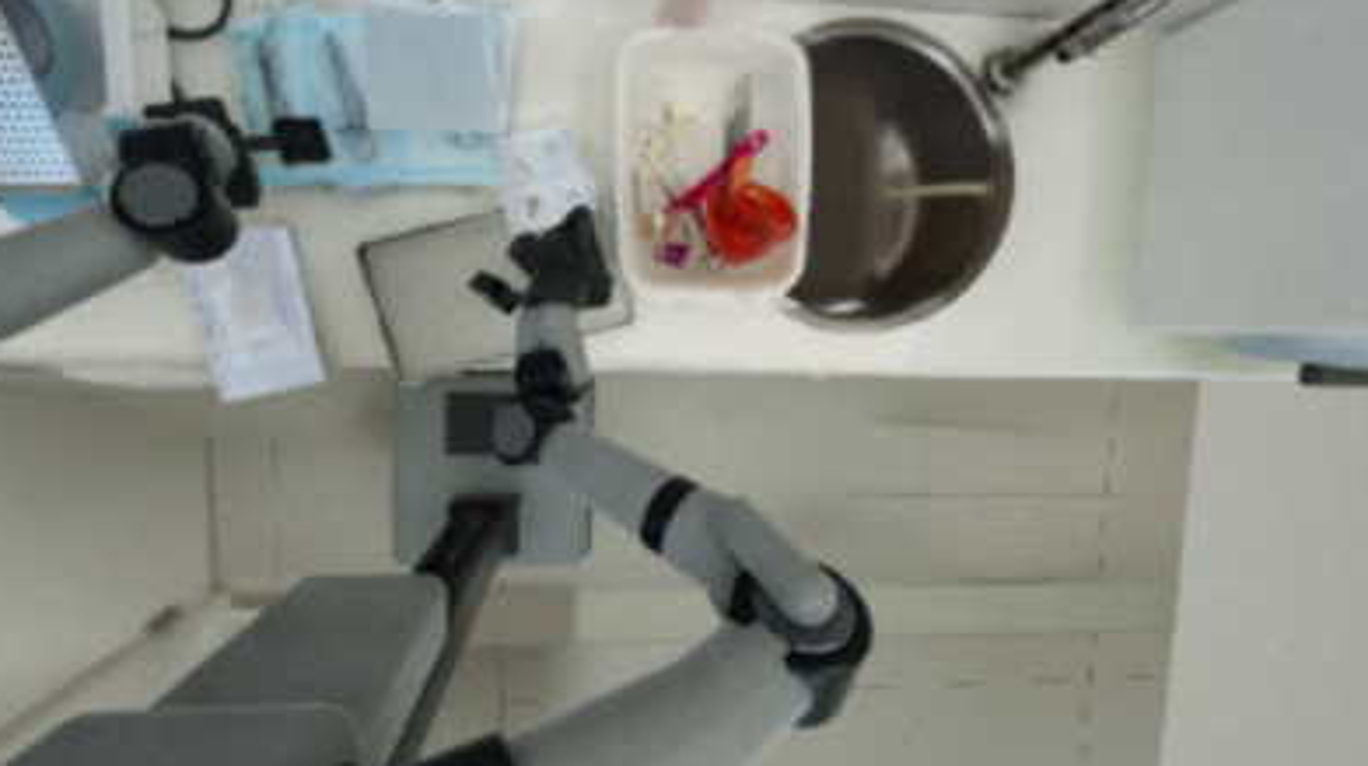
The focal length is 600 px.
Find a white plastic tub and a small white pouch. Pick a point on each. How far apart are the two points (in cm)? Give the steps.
White plastic tub: at (642, 82), depth ~ 71.4 cm
Small white pouch: at (551, 173), depth ~ 67.5 cm
Difference in the image plane ~ 15.9 cm
Depth difference = 71.4 - 67.5 = 3.9 cm
Distance = sqrt(difference in the image plane**2 + depth difference**2) = sqrt(15.9**2 + 3.9**2) = 16.4 cm
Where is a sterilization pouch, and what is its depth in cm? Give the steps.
Position in the image: (407, 61)
Edge pixels: (364, 55), (510, 63)
Size in pixels = sqrt((510 - 364)**2 + (63 - 55)**2) = 146 px
Actual size ~ 16.0 cm
Depth = focal length * actual size / size in pixels = 600 * 16.0 / 146 = 65.8 cm
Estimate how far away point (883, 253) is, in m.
0.912
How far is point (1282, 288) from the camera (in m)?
0.628
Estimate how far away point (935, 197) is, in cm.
88.1
